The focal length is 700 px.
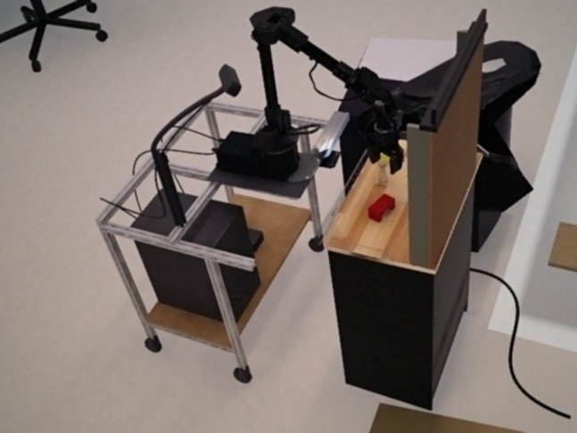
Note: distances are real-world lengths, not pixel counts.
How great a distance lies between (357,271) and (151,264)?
0.588 meters

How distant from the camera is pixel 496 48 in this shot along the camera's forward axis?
6.624 feet

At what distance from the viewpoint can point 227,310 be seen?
1694 millimetres

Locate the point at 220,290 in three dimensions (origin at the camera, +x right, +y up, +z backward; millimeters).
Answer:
(-161, -176, -1639)

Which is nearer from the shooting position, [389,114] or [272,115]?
[389,114]

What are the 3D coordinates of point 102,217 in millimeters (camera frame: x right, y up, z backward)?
(-448, -3, -1664)

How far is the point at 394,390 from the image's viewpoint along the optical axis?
1.797 metres

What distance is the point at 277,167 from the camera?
1634mm

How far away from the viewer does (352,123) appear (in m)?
1.952

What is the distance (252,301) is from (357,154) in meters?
0.523

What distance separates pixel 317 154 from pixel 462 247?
0.420 metres

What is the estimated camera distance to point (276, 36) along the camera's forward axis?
1378 millimetres

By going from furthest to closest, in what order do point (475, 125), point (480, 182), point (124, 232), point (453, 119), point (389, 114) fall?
point (480, 182) > point (124, 232) > point (475, 125) > point (389, 114) > point (453, 119)

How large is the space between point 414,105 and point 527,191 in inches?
16.15

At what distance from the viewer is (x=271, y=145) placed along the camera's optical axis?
157.6 centimetres

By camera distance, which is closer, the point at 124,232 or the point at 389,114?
the point at 389,114

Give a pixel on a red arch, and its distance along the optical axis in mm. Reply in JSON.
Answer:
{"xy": [389, 202], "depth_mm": 1542}

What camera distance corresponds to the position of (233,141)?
169.8 cm
